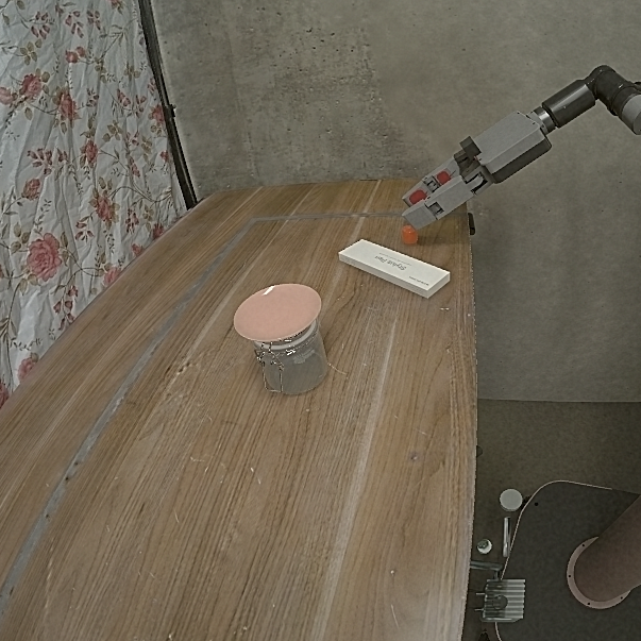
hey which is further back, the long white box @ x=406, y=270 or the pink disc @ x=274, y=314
the long white box

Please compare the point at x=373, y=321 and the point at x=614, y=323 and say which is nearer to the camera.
the point at x=373, y=321

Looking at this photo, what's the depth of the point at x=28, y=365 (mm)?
599mm

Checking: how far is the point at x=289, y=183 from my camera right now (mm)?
1071mm

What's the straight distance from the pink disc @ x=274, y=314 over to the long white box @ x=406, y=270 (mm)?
252mm

